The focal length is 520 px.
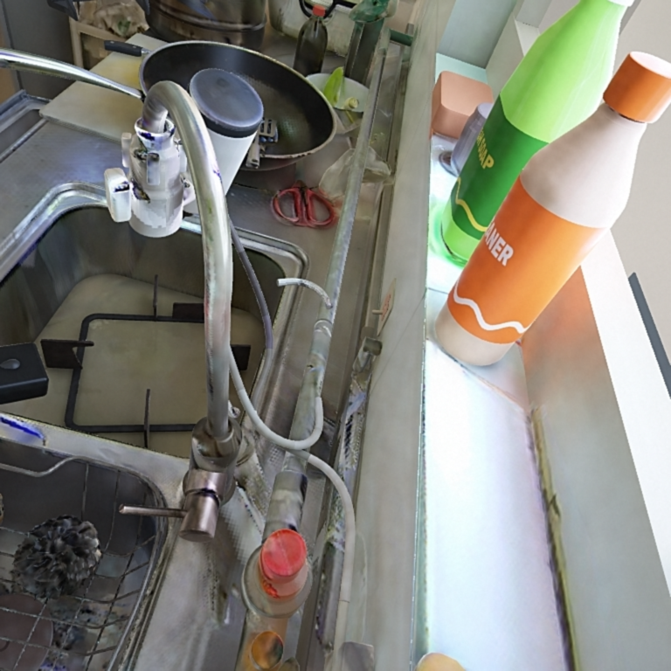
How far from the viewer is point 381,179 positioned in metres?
0.88

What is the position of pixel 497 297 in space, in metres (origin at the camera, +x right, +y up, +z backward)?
(0.108, 0.025, -0.345)

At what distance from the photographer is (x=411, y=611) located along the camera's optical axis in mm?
278

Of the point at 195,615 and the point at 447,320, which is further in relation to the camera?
the point at 195,615

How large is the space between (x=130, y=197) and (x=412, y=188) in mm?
369

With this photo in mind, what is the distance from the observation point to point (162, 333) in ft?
2.71

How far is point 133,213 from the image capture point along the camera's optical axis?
44.3cm

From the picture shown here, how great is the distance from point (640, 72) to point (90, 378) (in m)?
0.72

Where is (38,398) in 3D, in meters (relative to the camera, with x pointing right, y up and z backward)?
(-0.402, -0.086, -0.705)

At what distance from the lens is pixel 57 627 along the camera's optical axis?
1.984ft

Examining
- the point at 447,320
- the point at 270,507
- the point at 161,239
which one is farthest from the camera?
the point at 161,239

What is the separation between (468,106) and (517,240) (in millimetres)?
387

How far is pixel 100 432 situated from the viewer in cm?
69.3

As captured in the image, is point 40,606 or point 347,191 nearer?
point 40,606

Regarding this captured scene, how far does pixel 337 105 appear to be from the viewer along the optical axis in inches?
43.32

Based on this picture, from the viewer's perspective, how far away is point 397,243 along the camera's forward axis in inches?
26.44

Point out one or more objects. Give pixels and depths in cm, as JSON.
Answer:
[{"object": "wire sink basket", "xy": [116, 651], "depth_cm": 43.2}, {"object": "dark bottle", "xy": [313, 43], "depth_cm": 113.8}, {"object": "steel tap", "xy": [207, 486], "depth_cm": 45.8}, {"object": "steel wool scourer", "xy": [56, 554], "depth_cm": 52.0}]

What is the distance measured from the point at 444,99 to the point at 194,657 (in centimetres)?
63.9
